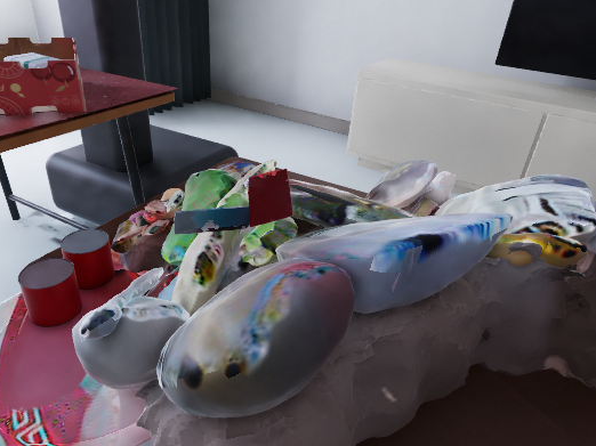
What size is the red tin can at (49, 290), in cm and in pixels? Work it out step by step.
Real size ≈ 9.5 cm
Edges: (43, 259), (57, 326)
Size in the image = sqrt((57 - 43)^2 + (326 - 259)^2) = 68 px
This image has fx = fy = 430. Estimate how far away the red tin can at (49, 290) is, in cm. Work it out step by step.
Depth = focal length * real size / size in the image = 430 * 9.5 / 68 = 60.1 cm
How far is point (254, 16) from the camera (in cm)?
246.7
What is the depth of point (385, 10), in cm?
208.3
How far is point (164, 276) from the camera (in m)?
0.645
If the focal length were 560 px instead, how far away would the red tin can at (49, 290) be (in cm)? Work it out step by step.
Depth = focal length * real size / size in the image = 560 * 9.5 / 68 = 78.2 cm
